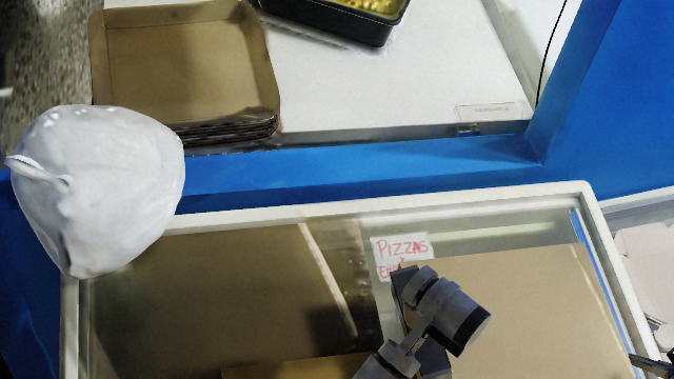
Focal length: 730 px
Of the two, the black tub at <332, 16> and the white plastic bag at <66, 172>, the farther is the black tub.
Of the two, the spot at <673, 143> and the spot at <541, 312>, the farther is the spot at <673, 143>.
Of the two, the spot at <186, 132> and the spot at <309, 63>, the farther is the spot at <309, 63>.
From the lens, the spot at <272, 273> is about 1.36 m away.
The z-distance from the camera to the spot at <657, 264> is 1.53 m.
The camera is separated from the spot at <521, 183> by 1.55 m.
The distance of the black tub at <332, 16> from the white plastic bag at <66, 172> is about 0.76 m.
